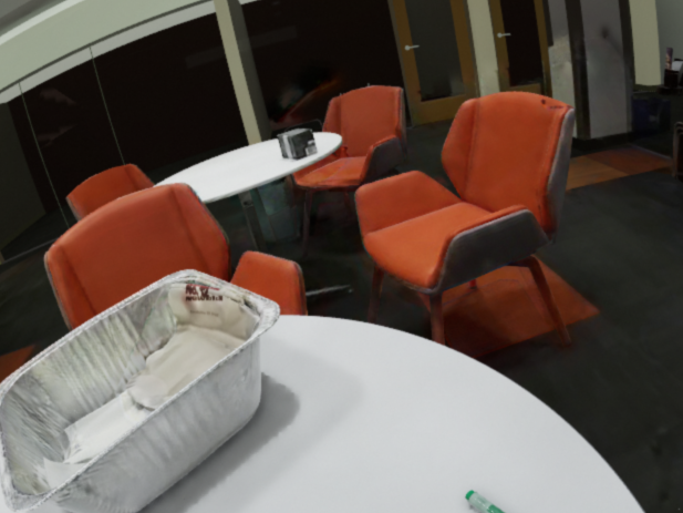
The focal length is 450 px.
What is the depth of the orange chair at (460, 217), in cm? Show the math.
Actual size ≈ 67.0 cm
Opposite edges: (357, 215), (560, 220)
Size in the image = √((560 − 357)² + (220 − 215)²) = 203 px
Distance from the camera = focal length × actual size / size in the image = 450 × 67.0 / 203 = 148.5 cm
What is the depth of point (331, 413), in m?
0.431
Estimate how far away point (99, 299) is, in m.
1.113
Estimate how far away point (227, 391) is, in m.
0.389
